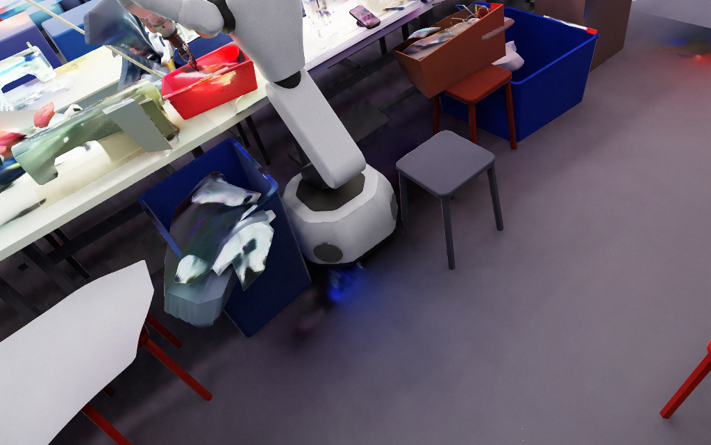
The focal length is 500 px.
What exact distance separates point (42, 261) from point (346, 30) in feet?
5.83

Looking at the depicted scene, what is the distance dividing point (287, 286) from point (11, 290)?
1.25 metres

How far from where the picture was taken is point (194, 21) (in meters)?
1.69

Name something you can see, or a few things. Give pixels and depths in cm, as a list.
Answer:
- orange-brown container (437, 74): 235.9 cm
- stool (469, 87): 241.6 cm
- smartphone (369, 19): 245.3 cm

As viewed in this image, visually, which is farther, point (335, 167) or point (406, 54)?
point (406, 54)

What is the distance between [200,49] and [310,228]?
1.24 m

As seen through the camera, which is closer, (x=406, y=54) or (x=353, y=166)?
(x=353, y=166)

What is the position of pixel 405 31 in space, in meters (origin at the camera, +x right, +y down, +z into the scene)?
(0.326, -1.232, 3.248)

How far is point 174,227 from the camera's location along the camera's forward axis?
1984 mm

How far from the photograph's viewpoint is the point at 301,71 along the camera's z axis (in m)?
2.06

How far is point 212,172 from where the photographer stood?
2191 millimetres

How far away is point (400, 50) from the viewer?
2.40 meters

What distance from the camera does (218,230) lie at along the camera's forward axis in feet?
6.16

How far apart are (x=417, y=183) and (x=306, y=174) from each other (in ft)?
1.89

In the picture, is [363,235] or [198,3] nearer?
[198,3]

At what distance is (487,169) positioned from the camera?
6.786ft

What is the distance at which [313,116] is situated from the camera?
6.693ft

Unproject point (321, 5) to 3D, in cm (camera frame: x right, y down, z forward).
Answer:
(-15.5, -99.9, 231.9)
